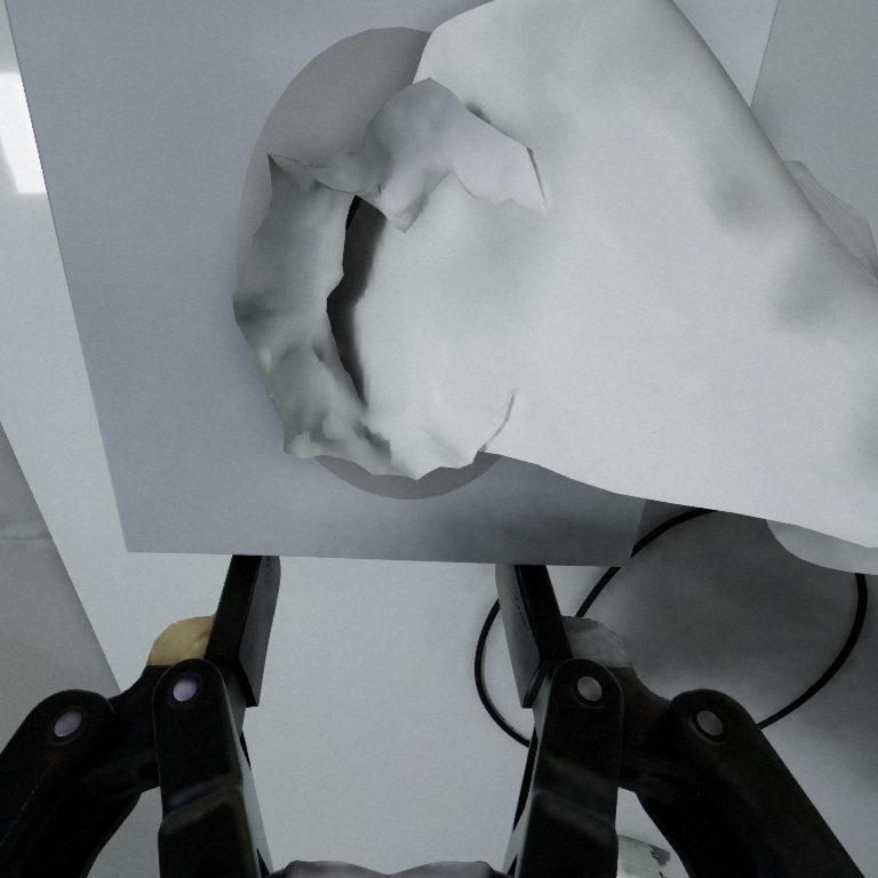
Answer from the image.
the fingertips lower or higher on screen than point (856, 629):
Higher.
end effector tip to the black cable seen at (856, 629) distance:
30.6cm.
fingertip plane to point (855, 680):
5.9cm.
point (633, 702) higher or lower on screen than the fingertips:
Lower.
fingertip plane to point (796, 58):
12.7cm.
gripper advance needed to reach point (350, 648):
6.5cm.
